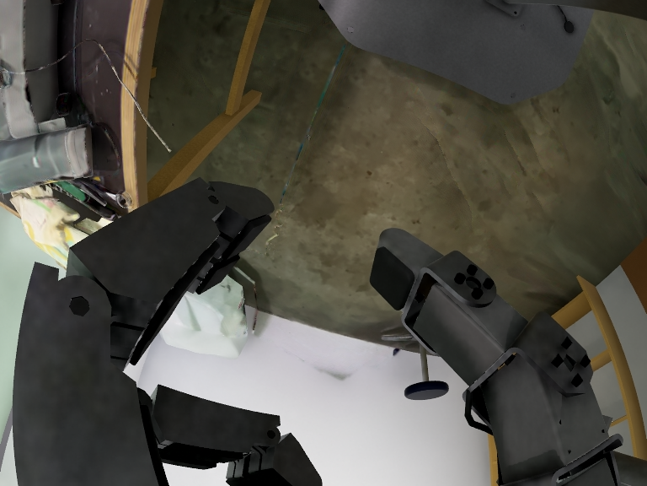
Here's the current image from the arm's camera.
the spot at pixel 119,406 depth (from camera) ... 30 mm
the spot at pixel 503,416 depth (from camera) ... 71 mm
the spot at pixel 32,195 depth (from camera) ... 234 mm
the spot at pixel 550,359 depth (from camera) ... 60 mm
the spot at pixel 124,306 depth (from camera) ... 45 mm
